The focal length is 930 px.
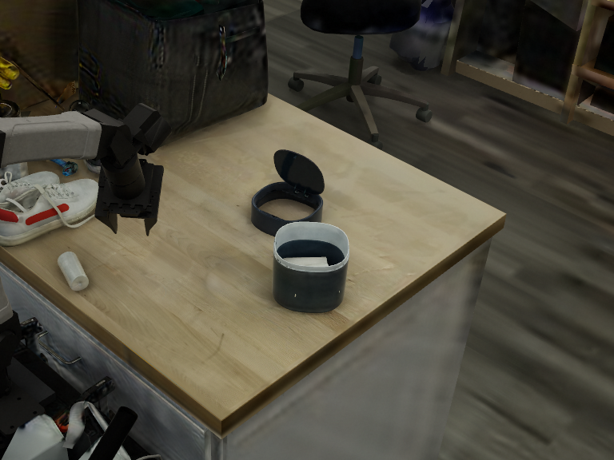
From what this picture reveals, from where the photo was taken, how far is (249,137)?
2113mm

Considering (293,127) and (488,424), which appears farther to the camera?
(488,424)

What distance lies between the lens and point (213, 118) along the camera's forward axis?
6.932ft

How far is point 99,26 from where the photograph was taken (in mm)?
1979

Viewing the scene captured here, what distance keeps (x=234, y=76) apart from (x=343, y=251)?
1.998ft

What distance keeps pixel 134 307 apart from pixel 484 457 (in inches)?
50.18

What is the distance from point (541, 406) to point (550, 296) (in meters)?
0.513

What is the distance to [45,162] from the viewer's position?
197.7 centimetres

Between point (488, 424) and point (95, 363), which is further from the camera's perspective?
point (488, 424)

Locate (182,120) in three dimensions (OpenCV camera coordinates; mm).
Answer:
(-272, -238, 2036)

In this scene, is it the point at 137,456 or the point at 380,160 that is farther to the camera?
the point at 380,160

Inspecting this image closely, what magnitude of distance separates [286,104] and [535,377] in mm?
1165

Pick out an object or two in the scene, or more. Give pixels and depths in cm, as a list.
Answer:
- dark grey container (305, 286): 160.2 cm
- light grey inner ring (308, 231): 169.3 cm
- dark blue lid (299, 176): 185.2 cm

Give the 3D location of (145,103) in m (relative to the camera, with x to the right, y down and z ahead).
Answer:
(-0.340, -0.266, 1.955)

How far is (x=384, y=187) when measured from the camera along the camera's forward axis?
1.984 m

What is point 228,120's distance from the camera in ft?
7.114

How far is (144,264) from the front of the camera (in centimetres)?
172.1

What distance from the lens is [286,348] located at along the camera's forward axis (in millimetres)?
1566
